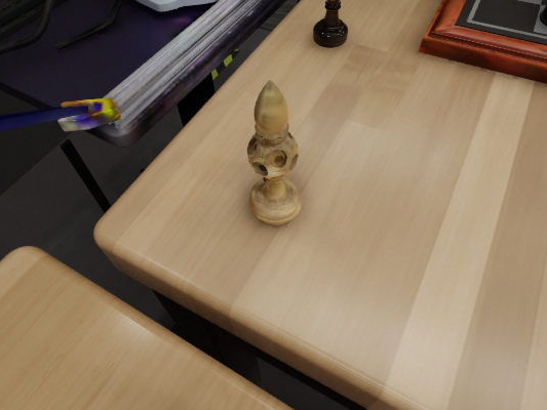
Question: Which object lies further away from the lens, the surface at column 94, row 347 or the surface at column 11, row 139?
Answer: surface at column 11, row 139

Question: Which object lies further away from the lens, the surface at column 207, row 359 or the surface at column 466, row 202?
Answer: surface at column 466, row 202

Question: Which object lies further away from the lens, the surface at column 44, row 259 or the surface at column 91, row 201?
Answer: surface at column 91, row 201

Question: Guess how far the surface at column 436, row 234 is from the lens. I need it in centimeters. Digits only.
Answer: 21.9

